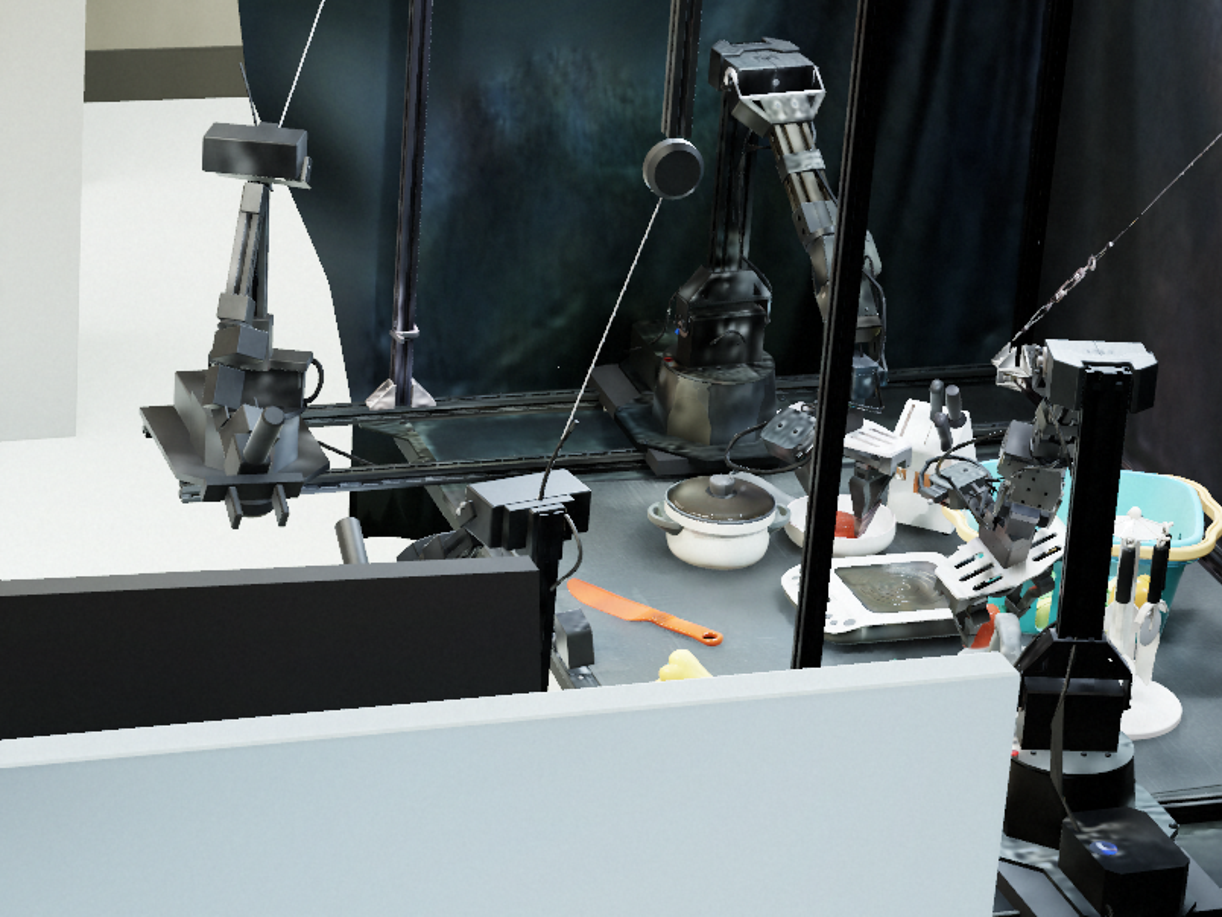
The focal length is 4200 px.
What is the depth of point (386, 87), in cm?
450.0
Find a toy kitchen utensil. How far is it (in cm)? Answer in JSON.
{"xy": [1125, 596], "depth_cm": 403.6}
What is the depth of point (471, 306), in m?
4.623
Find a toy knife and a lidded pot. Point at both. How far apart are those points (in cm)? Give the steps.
Toy knife: at (639, 613), depth ≈ 421.8 cm
Lidded pot: at (712, 505), depth ≈ 432.2 cm
Offset in the image plane ≈ 12.8 cm
Depth offset = 432.2 - 421.8 = 10.4 cm
Total distance = √(offset in the image plane² + depth offset²) = √(12.8² + 10.4²) = 16.5 cm
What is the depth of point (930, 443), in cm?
441.4
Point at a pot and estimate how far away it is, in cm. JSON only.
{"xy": [747, 543], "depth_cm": 432.6}
